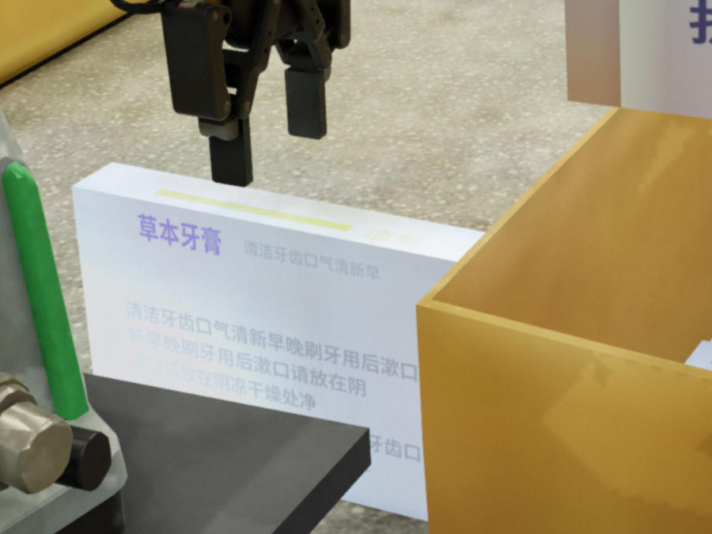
[request] depth of point x=543, y=491
Measure in inches.
[reply] About 29.8 in.
[request] Tell me how far into the scene point x=245, y=346 sits, measured from the camera. Measure in inches.
[reply] About 43.8 in.
[request] farther from camera: point x=262, y=382 than point x=473, y=440? (yes/no)
[reply] Yes.
[request] I need to know: is point x=303, y=69 over 100 in from the camera? (yes/no)
[reply] No.
[request] How much distance lies between point x=303, y=69 and point x=245, y=346, point to point in inches?
[reply] About 6.1 in.
[request] Which is nearer to us in this shot, point x=581, y=217 or point x=262, y=255?
[reply] Point x=581, y=217.
